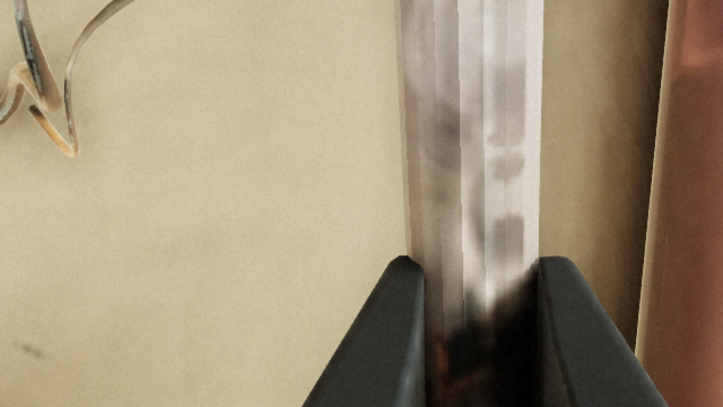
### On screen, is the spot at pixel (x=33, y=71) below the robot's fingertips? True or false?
false

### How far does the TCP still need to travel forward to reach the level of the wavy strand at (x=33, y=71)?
about 0.6 in

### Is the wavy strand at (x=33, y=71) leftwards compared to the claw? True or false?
true

